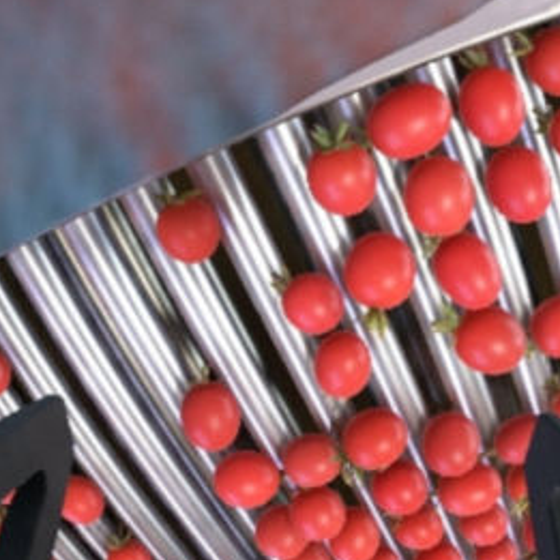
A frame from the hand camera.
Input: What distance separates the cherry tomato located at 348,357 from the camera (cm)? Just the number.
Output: 25.3
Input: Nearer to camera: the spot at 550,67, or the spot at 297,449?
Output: spot at 550,67
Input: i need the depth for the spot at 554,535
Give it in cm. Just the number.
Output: 9.8
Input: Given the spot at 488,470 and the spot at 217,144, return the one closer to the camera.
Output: spot at 217,144
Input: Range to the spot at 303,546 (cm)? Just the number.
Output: 30.0
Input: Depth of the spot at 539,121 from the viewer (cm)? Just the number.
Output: 23.0
